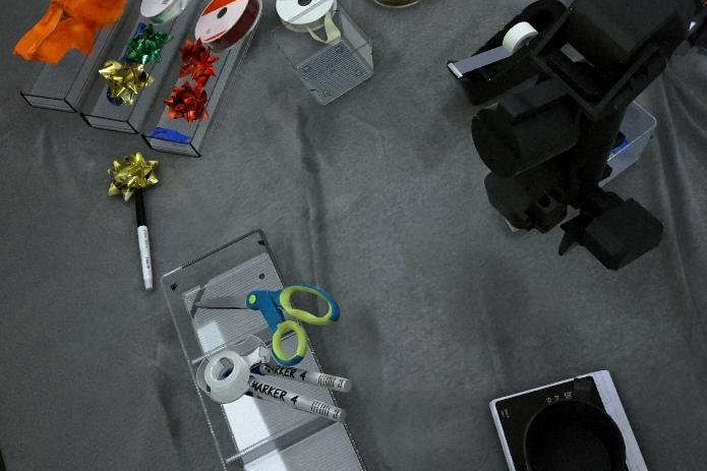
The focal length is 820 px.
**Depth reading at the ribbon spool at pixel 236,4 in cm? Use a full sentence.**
The estimated depth of the ribbon spool at pixel 236,4 from the camera is 110.2 cm.

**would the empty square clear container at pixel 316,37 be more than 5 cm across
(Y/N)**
Y

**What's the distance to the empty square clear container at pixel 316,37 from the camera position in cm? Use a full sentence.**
The empty square clear container at pixel 316,37 lies at roughly 108.8 cm from the camera.

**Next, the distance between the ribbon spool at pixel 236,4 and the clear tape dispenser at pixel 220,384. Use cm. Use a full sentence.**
The distance of the ribbon spool at pixel 236,4 from the clear tape dispenser at pixel 220,384 is about 51.4 cm.

